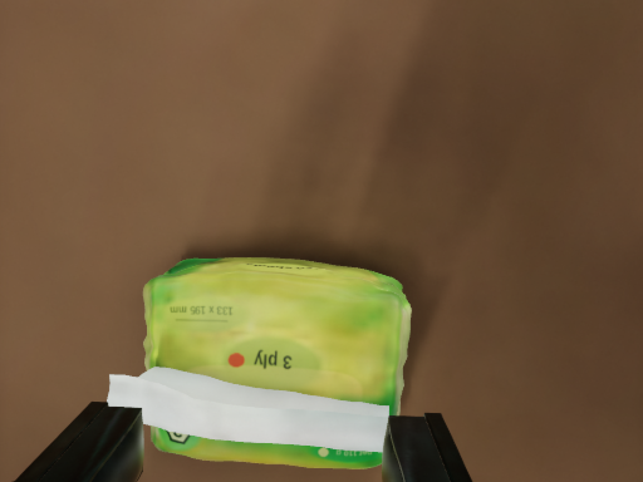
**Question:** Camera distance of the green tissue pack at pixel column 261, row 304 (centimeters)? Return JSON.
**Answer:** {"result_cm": 27.5}

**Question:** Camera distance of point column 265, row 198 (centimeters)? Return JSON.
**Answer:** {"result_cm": 32.3}

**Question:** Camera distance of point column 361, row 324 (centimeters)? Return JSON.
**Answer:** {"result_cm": 27.6}

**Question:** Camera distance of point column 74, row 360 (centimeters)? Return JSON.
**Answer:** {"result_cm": 34.7}

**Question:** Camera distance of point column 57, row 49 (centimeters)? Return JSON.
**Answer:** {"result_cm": 31.2}

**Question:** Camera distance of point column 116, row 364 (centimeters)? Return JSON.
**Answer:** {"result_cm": 34.6}

